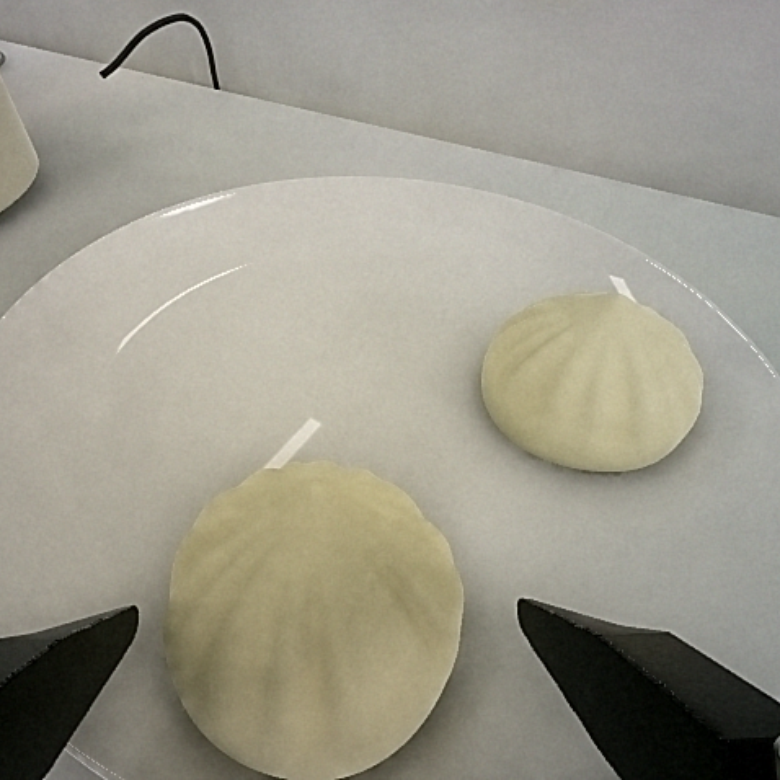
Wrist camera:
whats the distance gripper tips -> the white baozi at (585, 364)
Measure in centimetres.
11.5 centimetres from the fingertips.
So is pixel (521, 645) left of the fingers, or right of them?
Right, no doubt.
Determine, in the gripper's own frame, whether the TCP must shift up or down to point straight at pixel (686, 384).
In the end effector's frame, the vertical direction toward pixel (686, 384) is up.
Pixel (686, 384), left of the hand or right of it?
Looks like right.
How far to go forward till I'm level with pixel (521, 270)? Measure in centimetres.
Pixel (521, 270) is 14.0 centimetres ahead.
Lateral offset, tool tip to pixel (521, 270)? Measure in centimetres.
Looks like 10.6 centimetres right.
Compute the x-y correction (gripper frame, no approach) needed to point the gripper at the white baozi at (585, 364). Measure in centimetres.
It's 8.6 centimetres right and 6.5 centimetres up in the gripper's frame.
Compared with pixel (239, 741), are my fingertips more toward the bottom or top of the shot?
The fingertips are nearer the top of the shot than pixel (239, 741).
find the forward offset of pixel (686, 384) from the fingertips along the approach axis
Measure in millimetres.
Estimated 39 millimetres.
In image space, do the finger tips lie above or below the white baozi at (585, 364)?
The finger tips appear below the white baozi at (585, 364) in the shot.
